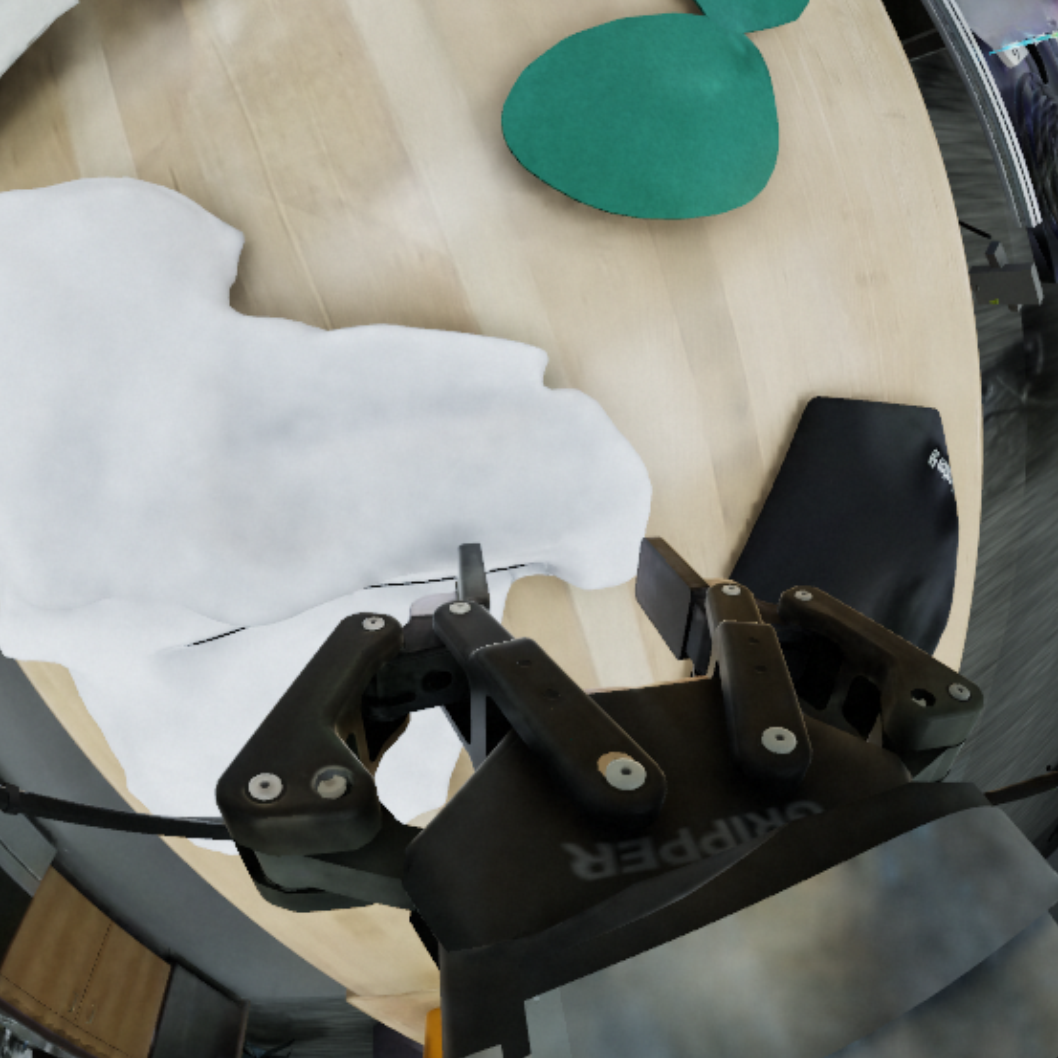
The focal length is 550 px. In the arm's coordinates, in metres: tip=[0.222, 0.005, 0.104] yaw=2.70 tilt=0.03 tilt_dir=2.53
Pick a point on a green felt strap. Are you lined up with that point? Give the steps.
Green felt strap: at (599, 146)
Spot straight below the gripper: (545, 539)
Error right in the image ≈ 0.025 m
Error up in the image ≈ 0.141 m
Image right, in the arm's axes = (cos(yaw), sin(yaw)) = (cos(2.70), sin(2.70)) = (-0.904, 0.427)
Image up, in the arm's axes = (-sin(yaw), cos(yaw)) = (-0.427, -0.904)
Move = error right * image right + error up * image up = 0.025 * (-0.904, 0.427) + 0.141 * (-0.427, -0.904) = (-0.083, -0.117) m
Target = tip + move = (0.222, 0.005) + (-0.083, -0.117) = (0.139, -0.112) m
Length of the move = sqrt((-0.083)^2 + (-0.117)^2) = 0.143 m
Lined up (within 0.02 m)? 0.143 >= 0.02, so no
